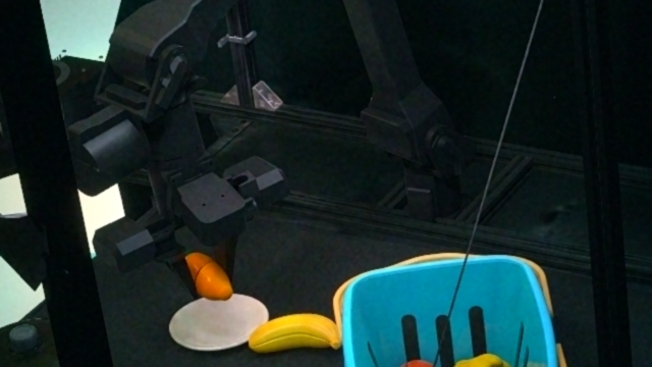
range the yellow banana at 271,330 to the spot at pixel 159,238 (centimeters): 17
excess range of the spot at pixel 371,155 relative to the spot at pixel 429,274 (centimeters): 46
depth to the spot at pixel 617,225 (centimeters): 178
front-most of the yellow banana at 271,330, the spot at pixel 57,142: spot at pixel 57,142
